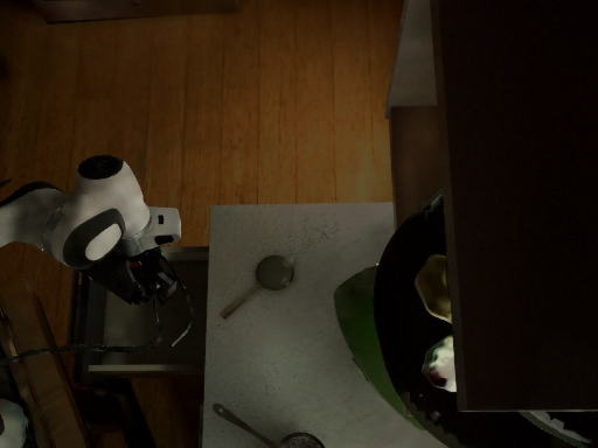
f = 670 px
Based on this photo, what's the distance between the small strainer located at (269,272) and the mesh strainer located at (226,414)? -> Approximately 0.30 m
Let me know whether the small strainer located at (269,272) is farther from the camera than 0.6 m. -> Yes
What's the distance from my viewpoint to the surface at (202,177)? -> Approximately 2.40 m
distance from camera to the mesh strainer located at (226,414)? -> Approximately 1.14 m
